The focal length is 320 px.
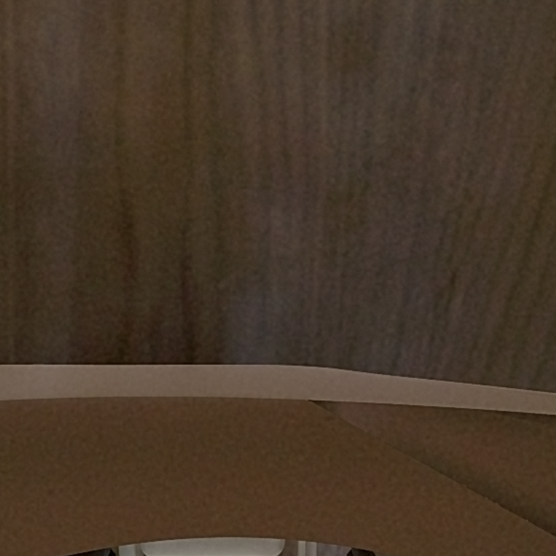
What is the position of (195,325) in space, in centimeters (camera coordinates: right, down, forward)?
(-2.6, 1.3, 9.0)

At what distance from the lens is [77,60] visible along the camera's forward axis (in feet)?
0.236

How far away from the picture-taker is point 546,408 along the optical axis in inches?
0.61

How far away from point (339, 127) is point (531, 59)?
0.167 feet

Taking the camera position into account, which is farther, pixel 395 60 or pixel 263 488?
pixel 395 60

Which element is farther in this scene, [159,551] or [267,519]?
[159,551]

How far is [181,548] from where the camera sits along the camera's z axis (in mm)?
75

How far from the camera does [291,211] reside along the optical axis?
0.291 feet

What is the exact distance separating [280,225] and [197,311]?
34 millimetres

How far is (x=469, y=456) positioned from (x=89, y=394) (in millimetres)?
29

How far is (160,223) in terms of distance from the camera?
0.273 feet

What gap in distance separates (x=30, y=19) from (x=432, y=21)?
100mm

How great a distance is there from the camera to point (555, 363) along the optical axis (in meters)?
0.112

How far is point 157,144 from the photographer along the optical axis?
0.260ft

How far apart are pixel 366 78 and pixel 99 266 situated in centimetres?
8.6

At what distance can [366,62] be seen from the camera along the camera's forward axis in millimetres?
85

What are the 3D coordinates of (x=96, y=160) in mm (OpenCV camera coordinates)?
(-49, -31, 77)

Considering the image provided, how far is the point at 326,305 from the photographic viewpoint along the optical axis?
0.096m

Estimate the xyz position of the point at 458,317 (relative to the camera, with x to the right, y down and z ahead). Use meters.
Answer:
(0.049, 0.010, 0.103)
